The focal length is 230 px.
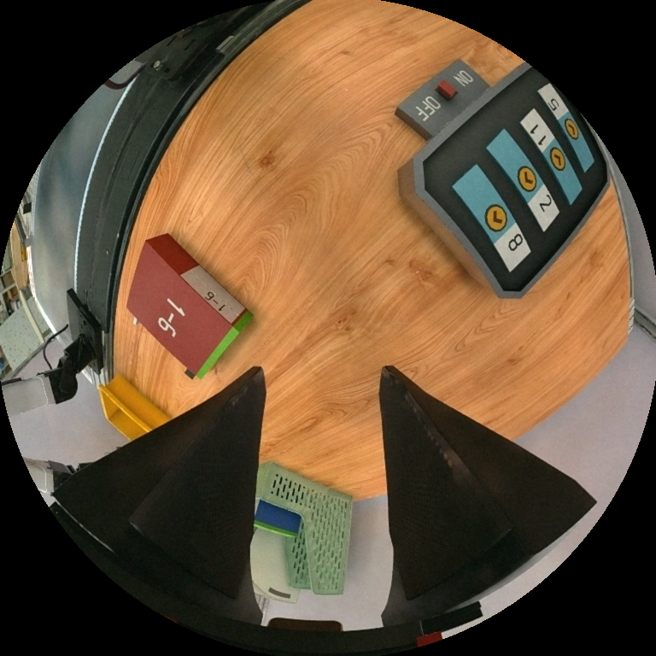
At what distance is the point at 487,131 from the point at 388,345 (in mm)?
215

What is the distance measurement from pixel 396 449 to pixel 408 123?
21.2cm

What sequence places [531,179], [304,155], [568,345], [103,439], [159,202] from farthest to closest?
[103,439] → [568,345] → [159,202] → [304,155] → [531,179]

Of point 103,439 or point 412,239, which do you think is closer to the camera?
point 412,239

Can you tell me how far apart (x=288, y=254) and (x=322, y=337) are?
0.093 metres

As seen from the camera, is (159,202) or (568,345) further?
(568,345)

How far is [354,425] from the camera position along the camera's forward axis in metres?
0.313

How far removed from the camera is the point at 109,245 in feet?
0.669

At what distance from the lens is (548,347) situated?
20.6 centimetres

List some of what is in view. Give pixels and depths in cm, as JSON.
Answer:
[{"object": "dark grey box", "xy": [449, 108], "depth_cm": 9.8}, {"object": "green divided basket", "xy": [327, 542], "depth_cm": 34.5}, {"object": "red box", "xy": [156, 303], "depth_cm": 20.0}, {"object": "yellow bin", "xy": [132, 408], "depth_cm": 33.9}]

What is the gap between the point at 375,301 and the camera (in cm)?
21.1

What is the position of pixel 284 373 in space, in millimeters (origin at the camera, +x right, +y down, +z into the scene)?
(-53, 56, 274)

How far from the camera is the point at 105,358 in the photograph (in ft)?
1.131

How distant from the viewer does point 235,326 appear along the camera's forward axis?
20.4cm

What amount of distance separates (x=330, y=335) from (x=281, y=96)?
240 millimetres

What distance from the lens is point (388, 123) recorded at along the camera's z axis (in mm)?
128

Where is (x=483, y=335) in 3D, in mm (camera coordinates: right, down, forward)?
(173, 8, 213)

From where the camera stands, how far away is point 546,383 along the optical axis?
0.236 metres
